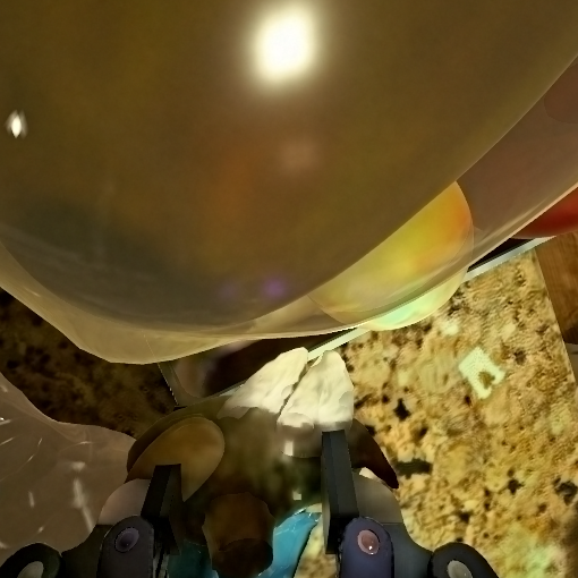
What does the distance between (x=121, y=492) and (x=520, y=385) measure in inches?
10.98

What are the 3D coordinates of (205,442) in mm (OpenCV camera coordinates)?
(-25, 46, 101)

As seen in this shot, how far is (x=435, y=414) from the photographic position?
9.78 inches

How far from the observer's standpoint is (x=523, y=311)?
0.264 metres

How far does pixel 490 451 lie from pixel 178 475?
25.2 cm

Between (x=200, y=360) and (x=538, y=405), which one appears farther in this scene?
(x=538, y=405)

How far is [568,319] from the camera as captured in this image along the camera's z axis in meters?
1.402

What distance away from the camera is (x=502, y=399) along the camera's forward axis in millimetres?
260

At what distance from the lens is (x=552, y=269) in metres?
1.384

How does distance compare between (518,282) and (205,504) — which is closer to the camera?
(205,504)

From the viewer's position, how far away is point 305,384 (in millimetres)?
110

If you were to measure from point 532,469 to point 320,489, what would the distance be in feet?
0.801

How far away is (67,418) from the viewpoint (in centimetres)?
19.7

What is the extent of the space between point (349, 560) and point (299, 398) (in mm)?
43

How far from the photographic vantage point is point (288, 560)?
218mm

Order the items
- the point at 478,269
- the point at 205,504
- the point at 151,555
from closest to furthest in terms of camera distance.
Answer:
the point at 151,555, the point at 205,504, the point at 478,269

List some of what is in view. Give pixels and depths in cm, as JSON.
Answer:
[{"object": "garlic", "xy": [281, 405], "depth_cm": 11.1}]

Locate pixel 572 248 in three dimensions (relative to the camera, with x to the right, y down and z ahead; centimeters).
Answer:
(111.8, -15.3, 140.4)
